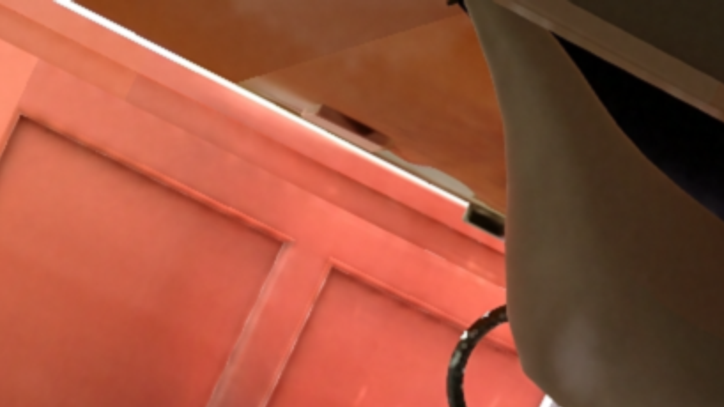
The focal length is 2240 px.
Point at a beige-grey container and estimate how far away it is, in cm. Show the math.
Position in the image: (599, 301)
Opposite edges: (534, 383), (685, 193)
Apparent size = √((685 − 534)² + (383 − 193)²) = 243 px
True size ≈ 14.1 cm
Depth = focal length × true size / apparent size = 2240 × 14.1 / 243 = 130.0 cm
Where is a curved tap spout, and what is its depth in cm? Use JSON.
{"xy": [457, 360], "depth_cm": 219.8}
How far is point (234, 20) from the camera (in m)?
2.013
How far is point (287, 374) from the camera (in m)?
3.311
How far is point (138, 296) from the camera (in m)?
3.253
